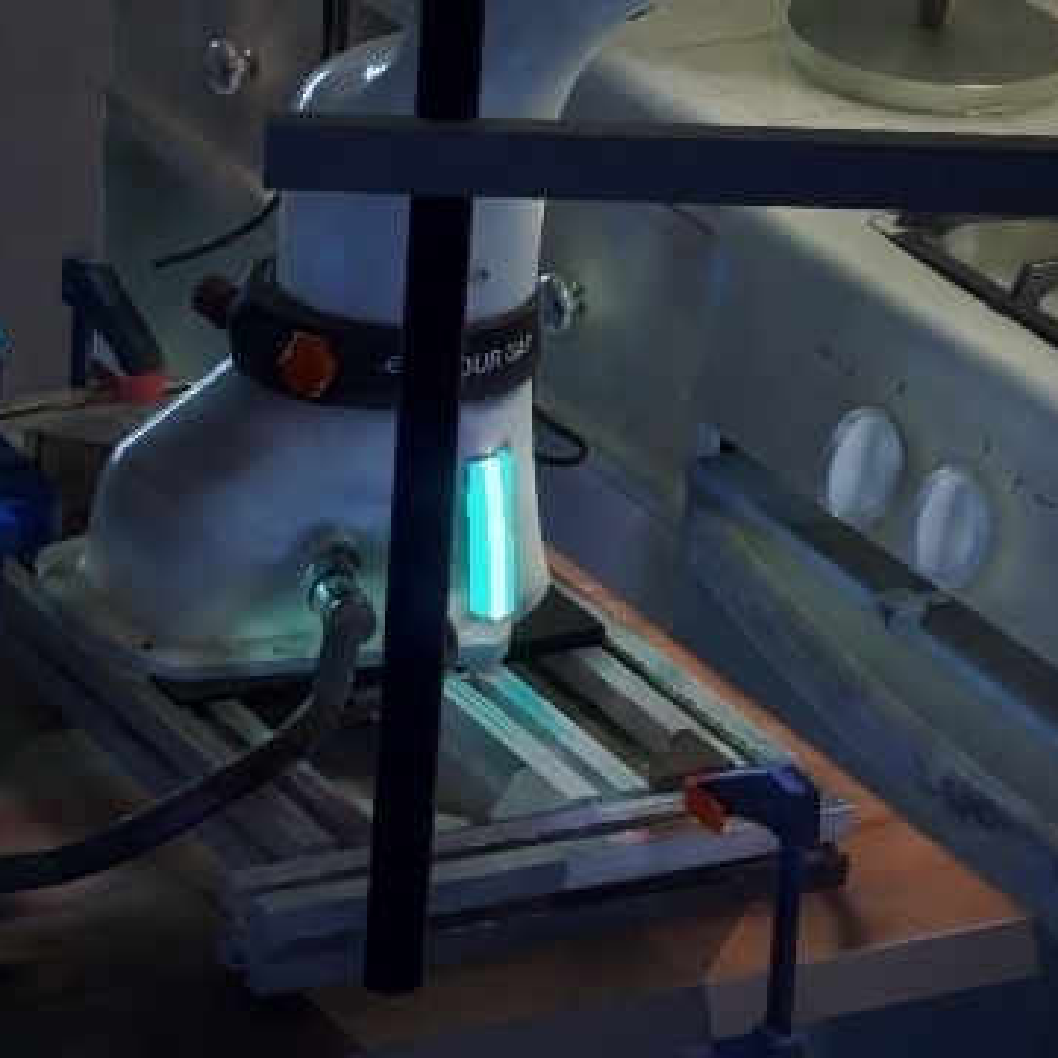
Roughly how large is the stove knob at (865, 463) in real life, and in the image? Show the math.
Physical span ≈ 5.3 cm
Edge pixels: (840, 516), (890, 414)
Apparent span = sqrt((890 - 840)^2 + (516 - 414)^2) = 114 px
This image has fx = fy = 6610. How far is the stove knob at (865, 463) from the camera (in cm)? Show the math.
Distance = focal length * physical span / apparent span = 6610 * 5.3 / 114 = 307.3 cm
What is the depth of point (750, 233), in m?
3.19
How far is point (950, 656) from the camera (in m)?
3.05
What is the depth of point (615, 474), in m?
3.43
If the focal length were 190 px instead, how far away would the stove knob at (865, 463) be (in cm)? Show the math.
Distance = focal length * physical span / apparent span = 190 * 5.3 / 114 = 8.8 cm
